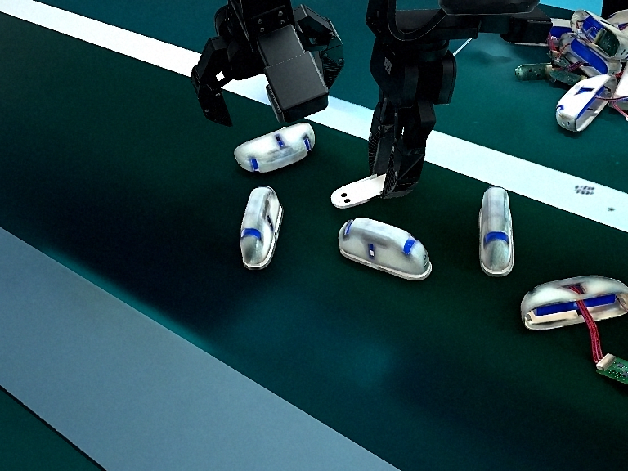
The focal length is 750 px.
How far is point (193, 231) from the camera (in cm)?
82.9
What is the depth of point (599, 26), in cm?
90.3
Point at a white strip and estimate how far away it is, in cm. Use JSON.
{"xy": [527, 184], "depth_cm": 80.1}
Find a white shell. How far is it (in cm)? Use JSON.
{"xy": [496, 203], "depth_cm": 72.1}
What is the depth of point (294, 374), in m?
0.677
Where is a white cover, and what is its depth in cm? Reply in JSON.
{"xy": [373, 186], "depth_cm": 80.5}
